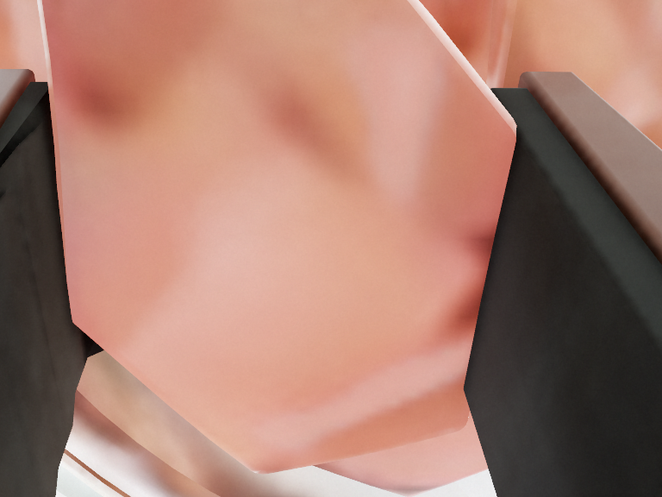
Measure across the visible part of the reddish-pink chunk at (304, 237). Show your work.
Physical size ≈ 3.4 cm
Opposite edges: (62, 237), (494, 237)
Apparent size = 494 - 62 = 432 px
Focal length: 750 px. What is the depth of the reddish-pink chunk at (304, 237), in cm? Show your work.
Depth = focal length * physical size / apparent size = 750 * 3.4 / 432 = 5.9 cm
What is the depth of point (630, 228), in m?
0.043
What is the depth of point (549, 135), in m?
0.053
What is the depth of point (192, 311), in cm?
6.3
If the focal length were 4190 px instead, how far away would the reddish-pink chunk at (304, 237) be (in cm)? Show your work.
Depth = focal length * physical size / apparent size = 4190 * 3.4 / 432 = 33.0 cm
